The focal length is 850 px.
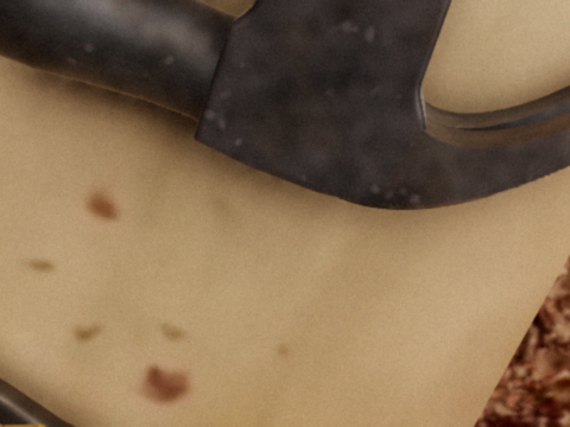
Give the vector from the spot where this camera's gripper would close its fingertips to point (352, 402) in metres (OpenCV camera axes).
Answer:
(0.009, 0.019, 0.108)

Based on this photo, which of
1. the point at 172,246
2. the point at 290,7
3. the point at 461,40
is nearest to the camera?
the point at 290,7

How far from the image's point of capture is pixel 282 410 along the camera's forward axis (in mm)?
208

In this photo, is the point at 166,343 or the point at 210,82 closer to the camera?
the point at 210,82

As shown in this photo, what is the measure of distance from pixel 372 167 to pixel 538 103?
0.04m

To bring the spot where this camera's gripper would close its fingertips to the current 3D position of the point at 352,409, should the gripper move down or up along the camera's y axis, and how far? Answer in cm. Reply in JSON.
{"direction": "down", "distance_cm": 2.1}

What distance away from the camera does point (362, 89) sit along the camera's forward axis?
0.15 meters

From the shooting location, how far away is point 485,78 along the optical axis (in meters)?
0.17

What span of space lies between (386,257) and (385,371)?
30mm

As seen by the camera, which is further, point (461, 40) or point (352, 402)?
point (352, 402)

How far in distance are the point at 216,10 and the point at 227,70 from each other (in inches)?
0.59

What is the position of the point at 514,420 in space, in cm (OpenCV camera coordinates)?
(13.1, 11.8, 48.0)

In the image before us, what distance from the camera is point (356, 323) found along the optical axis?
19.6cm

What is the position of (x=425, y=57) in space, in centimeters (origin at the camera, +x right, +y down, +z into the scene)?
(2.4, -2.7, 14.7)

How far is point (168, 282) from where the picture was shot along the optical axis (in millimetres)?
199

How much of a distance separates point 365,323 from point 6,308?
0.285 feet

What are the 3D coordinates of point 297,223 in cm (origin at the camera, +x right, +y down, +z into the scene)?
(0.3, 0.2, 18.9)

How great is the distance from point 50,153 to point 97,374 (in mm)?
57

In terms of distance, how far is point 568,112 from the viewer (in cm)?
16.2

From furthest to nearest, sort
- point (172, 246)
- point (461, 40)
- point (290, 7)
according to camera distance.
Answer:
point (172, 246) → point (461, 40) → point (290, 7)

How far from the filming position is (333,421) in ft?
0.68

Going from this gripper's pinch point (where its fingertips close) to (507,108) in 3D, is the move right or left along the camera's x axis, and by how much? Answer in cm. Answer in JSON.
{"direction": "right", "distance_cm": 3.9}

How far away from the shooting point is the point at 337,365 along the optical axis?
0.660 ft

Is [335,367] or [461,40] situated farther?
[335,367]

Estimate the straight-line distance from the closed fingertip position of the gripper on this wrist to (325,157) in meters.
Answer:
0.07

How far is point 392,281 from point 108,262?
0.07 m

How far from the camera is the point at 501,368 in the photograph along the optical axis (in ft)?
0.64
